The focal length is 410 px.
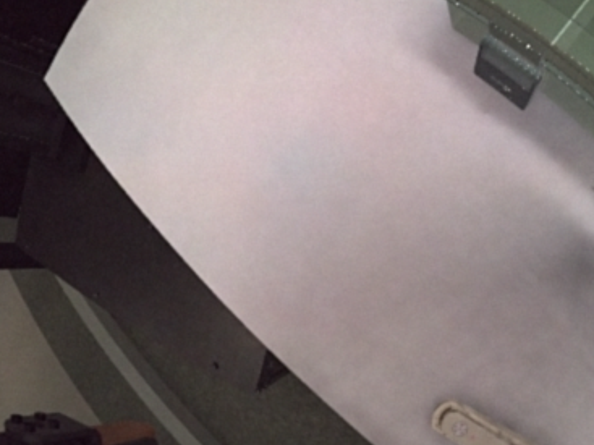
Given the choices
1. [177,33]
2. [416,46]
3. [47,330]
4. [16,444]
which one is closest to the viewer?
[16,444]

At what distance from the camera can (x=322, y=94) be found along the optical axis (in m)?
0.18

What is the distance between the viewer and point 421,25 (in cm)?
16.0

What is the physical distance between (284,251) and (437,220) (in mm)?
68

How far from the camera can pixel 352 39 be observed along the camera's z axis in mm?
173

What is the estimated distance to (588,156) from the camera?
0.13m

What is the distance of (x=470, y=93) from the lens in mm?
151

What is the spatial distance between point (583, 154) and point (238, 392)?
94.3 centimetres

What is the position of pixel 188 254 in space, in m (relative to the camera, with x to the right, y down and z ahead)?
(-0.055, 0.016, 0.201)

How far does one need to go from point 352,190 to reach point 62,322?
1.40 metres

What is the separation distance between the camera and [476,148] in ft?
0.49

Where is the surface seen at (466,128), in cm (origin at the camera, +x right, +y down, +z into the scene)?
(6.8, -3.8, 15.1)

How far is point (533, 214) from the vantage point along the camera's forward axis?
13.9 cm

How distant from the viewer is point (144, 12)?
232mm

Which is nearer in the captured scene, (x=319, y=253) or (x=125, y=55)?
(x=319, y=253)

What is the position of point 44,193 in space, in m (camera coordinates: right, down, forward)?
(-0.465, -0.053, 0.652)

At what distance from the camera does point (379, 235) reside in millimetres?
163

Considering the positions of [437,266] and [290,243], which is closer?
[437,266]

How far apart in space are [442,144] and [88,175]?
595 millimetres

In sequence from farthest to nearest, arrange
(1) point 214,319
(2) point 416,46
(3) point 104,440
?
(1) point 214,319 → (2) point 416,46 → (3) point 104,440

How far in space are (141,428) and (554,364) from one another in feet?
0.51

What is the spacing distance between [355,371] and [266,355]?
0.31m

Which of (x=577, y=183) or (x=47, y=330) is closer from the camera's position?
(x=577, y=183)
